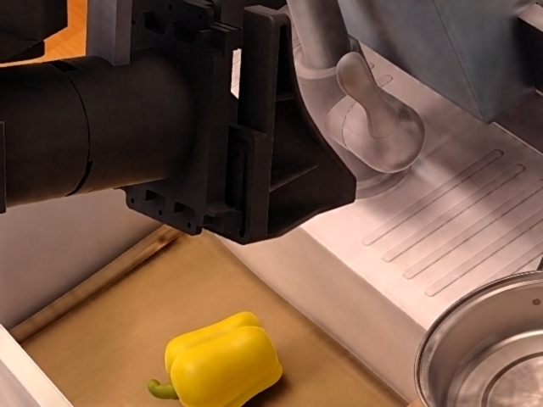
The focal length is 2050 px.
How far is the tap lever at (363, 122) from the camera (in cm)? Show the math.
True size ≈ 3.3 cm
Edges: (344, 142), (392, 95)
Size in the image = √((392 - 344)² + (142 - 95)²) = 67 px
Depth = focal length × true size / size in the image = 2050 × 3.3 / 67 = 101.0 cm
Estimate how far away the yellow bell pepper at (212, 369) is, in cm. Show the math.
True size ≈ 7.1 cm
Edges: (151, 394), (273, 346)
Size in the image = √((273 - 151)² + (394 - 346)²) = 131 px
Depth = focal length × true size / size in the image = 2050 × 7.1 / 131 = 111.1 cm
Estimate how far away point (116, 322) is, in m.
1.194
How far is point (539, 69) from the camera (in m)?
0.973
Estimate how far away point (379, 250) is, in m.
1.013
